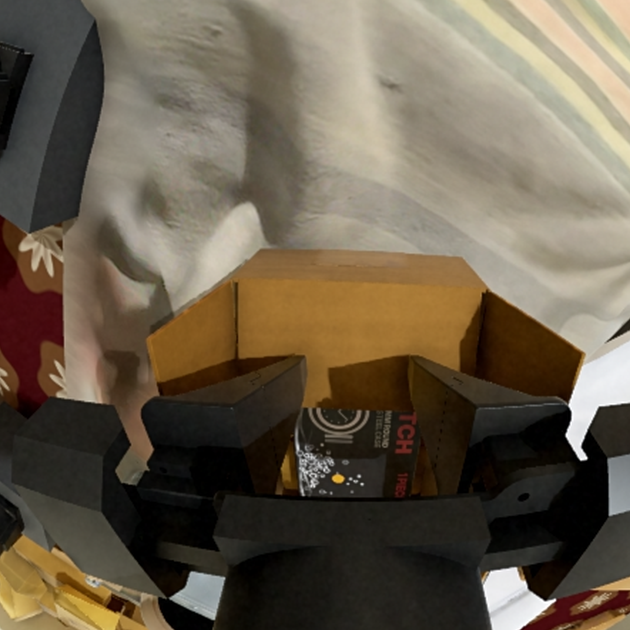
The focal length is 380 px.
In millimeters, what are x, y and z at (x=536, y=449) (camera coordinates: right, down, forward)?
(53, 33, 79)

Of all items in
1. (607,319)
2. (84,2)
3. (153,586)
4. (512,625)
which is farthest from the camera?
(512,625)

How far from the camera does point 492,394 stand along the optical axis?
0.302 feet

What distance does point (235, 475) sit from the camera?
0.10 m

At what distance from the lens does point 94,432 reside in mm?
80

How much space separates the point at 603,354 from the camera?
259 mm

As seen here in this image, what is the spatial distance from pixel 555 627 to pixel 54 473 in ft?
3.76

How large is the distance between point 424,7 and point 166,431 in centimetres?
19.1

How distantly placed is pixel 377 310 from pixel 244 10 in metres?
0.14

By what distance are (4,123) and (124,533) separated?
0.23 meters

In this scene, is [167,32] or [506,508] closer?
[506,508]

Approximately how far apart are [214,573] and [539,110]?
0.778ft

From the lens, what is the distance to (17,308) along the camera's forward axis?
367 mm

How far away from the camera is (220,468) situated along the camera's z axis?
91 mm

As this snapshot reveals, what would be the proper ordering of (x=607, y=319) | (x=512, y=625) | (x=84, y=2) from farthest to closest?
1. (x=512, y=625)
2. (x=607, y=319)
3. (x=84, y=2)

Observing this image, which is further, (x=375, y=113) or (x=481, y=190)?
(x=481, y=190)

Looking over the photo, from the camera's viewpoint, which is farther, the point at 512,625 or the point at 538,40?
the point at 512,625

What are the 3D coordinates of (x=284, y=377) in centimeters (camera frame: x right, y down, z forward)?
(-1.1, 2.1, 12.8)

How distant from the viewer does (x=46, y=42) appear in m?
0.14

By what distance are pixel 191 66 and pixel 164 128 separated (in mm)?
50

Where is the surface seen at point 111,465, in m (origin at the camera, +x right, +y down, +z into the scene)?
(-0.048, 0.034, 0.075)

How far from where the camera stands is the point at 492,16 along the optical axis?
12.8 centimetres

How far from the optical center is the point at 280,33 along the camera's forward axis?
0.435ft
